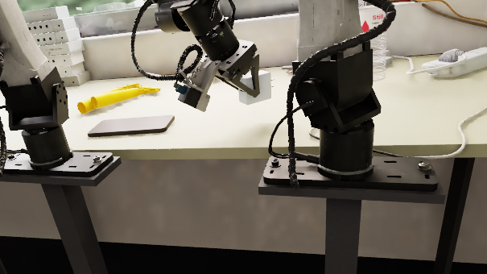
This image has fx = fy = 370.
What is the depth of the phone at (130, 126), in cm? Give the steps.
True size ~ 17.4 cm
Opposite edges: (91, 129), (171, 123)
Size in pixels = sqrt((171 - 91)**2 + (129 - 123)**2) = 80 px
Depth = focal length * true size / size in pixels = 370 * 17.4 / 80 = 80.5 cm
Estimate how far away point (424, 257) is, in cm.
133.9
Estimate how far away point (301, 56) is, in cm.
42.1
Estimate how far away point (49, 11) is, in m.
1.18
